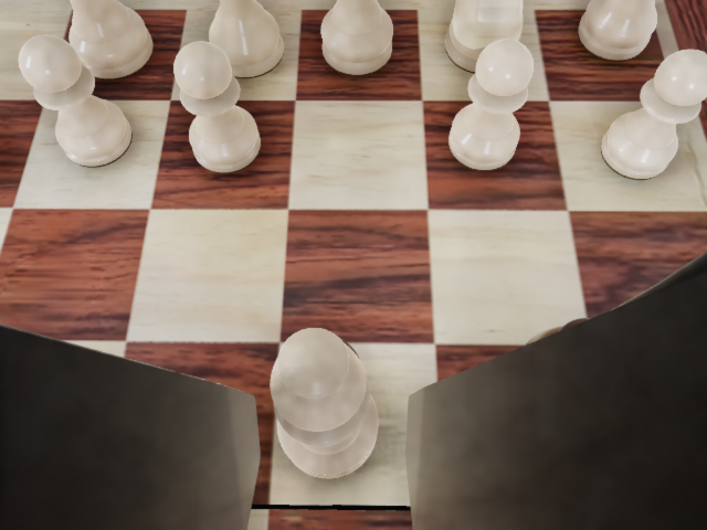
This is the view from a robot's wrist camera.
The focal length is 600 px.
fingers to the white bishop located at x=344, y=29 forward along the gripper's axis (millimetres): 82
the spot at x=383, y=241 observed depth (millimetres): 127
nearest fingertip candidate the spot at x=541, y=248 vs the spot at x=34, y=159: spot at x=541, y=248
lateral and vertical TCP move to the white bishop located at x=344, y=29 (millimetres): right 1, up 45
the spot at x=383, y=241 offset above or below gripper aim (wrist camera) (millimetres): up 6
the spot at x=383, y=241 L-R distance from jaws (millimetres): right 9
